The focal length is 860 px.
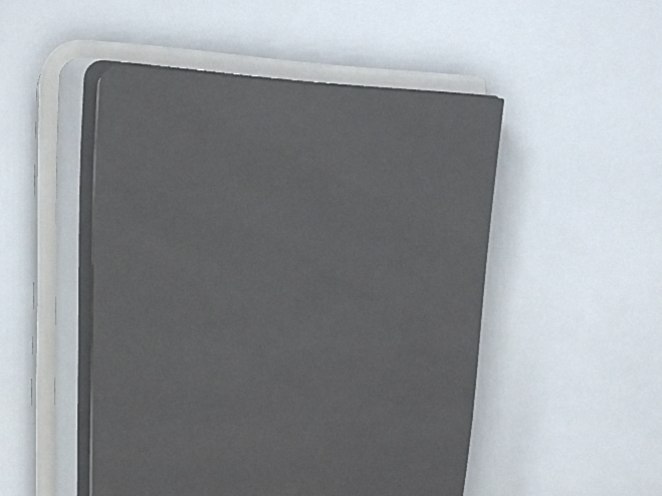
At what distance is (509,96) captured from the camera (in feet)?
0.661

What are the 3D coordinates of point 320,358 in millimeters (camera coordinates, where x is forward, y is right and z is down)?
(183, -2, 24)

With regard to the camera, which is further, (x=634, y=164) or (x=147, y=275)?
(x=634, y=164)

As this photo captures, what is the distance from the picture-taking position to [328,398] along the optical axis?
184 millimetres

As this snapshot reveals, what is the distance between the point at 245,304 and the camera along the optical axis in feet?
0.597

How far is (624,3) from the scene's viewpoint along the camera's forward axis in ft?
0.655

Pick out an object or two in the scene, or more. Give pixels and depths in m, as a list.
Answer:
- dark grey rectangular slab [198,276]: 0.181 m

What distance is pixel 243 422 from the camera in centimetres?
18.4

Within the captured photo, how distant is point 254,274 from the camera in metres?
0.181

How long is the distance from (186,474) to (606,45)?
13.4cm

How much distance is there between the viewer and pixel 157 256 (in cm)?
18.0

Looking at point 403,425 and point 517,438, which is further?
point 517,438

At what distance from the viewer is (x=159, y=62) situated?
0.619 ft

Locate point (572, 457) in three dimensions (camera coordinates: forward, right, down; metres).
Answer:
(0.210, 0.059, 0.052)

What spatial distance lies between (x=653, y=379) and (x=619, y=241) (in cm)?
3.5

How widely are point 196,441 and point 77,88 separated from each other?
0.257ft
